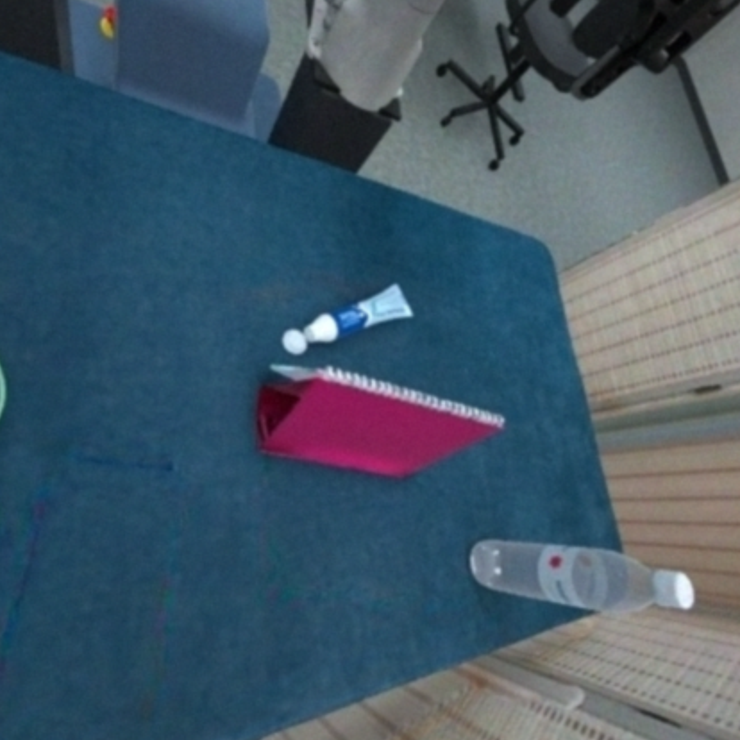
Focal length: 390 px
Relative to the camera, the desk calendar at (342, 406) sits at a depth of 13.7 in.
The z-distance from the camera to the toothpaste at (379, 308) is 21.4 in.
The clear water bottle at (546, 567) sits 17.4 in from the camera.
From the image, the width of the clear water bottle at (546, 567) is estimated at 2.4 in.
